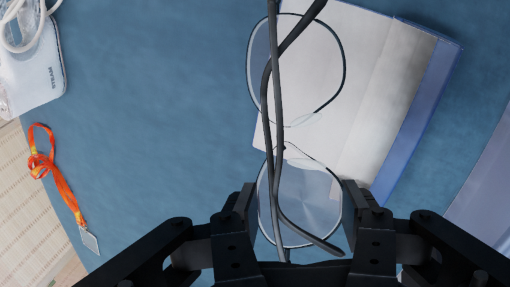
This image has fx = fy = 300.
In the end effector's own frame, reaching the white garment steamer at (17, 5) takes a move of 272 mm to the left, 151 mm up and 64 mm forward.
